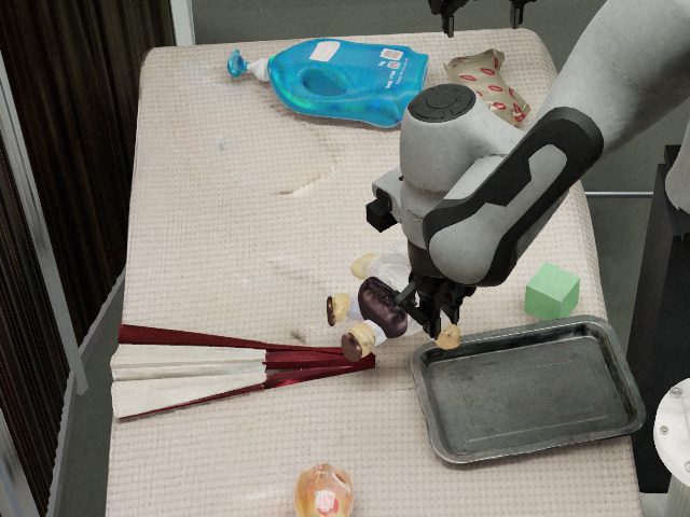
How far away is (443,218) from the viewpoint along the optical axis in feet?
4.49

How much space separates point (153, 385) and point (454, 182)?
49.5 centimetres

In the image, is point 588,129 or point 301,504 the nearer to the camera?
point 588,129

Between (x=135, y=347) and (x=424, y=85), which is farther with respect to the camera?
(x=424, y=85)

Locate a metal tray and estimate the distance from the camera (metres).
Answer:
[588, 366], 1.737 metres

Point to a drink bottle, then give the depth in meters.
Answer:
[325,490], 1.554 meters

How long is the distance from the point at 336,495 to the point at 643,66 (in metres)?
0.61

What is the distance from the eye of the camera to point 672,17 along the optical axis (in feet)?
3.78

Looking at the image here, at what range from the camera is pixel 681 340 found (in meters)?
2.05

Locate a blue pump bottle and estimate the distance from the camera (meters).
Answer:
(354, 87), 2.027 meters

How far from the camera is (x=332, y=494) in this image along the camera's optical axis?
155.4 centimetres

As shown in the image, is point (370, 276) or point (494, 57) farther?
point (494, 57)

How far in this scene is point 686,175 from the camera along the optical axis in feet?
6.13

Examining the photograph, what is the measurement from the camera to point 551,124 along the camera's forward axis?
1.25m

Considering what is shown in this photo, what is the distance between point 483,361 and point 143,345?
1.386 feet

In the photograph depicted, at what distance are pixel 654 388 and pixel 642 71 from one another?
1.02 metres

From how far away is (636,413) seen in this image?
1.67 metres

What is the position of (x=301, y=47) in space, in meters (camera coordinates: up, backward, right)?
(0.308, -2.082, -0.064)

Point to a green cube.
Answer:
(556, 301)

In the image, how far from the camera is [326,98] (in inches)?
79.70

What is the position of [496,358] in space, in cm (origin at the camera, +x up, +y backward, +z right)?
(-12.3, -175.2, 18.6)
